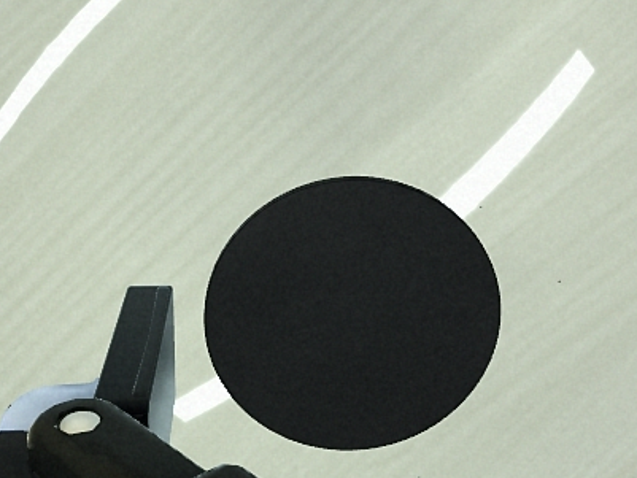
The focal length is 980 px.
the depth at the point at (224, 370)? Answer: ~19.1 centimeters.
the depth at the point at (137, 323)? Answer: ~14.0 centimeters.
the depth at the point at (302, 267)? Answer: ~18.3 centimeters.
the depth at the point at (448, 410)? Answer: ~19.8 centimeters.
